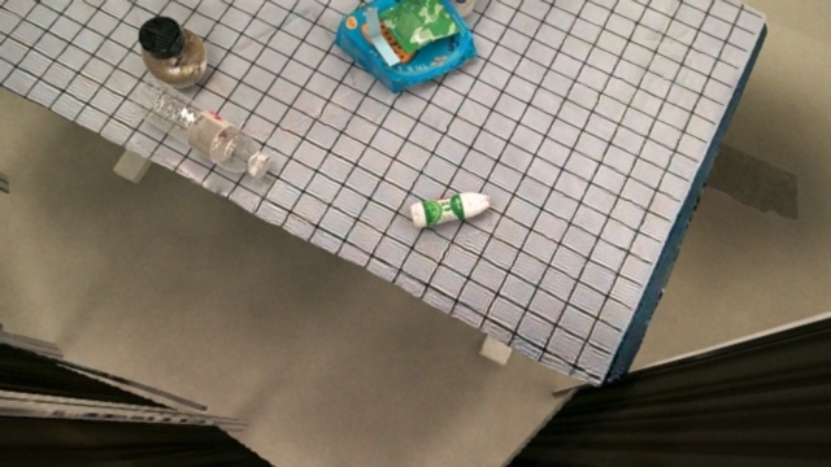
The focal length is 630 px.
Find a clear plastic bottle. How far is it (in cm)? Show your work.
Pixel: (190, 114)
Edges: (137, 90), (258, 164)
Size in pixels = √((258 − 137)² + (164 − 90)²) = 142 px
Physical size ≈ 21.5 cm
Depth = focal length × physical size ÷ size in pixels = 630 × 21.5 ÷ 142 = 95.4 cm
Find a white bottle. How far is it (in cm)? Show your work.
Pixel: (449, 208)
Edges: (411, 216), (489, 200)
Size in pixels = √((489 − 411)² + (216 − 200)²) = 80 px
Physical size ≈ 11.8 cm
Depth = focal length × physical size ÷ size in pixels = 630 × 11.8 ÷ 80 = 92.9 cm
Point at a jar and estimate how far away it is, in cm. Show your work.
Pixel: (195, 64)
Edges: (150, 73), (205, 47)
Size in pixels = √((205 − 150)² + (73 − 47)²) = 61 px
Physical size ≈ 9.0 cm
Depth = focal length × physical size ÷ size in pixels = 630 × 9.0 ÷ 61 = 93.0 cm
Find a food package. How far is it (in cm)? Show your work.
Pixel: (409, 23)
Edges: (392, 35), (445, 9)
Size in pixels = √((445 − 392)² + (35 − 9)²) = 59 px
Physical size ≈ 9.7 cm
Depth = focal length × physical size ÷ size in pixels = 630 × 9.7 ÷ 59 = 103.6 cm
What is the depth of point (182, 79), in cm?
96.7
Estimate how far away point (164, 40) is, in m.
0.92
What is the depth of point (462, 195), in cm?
92.6
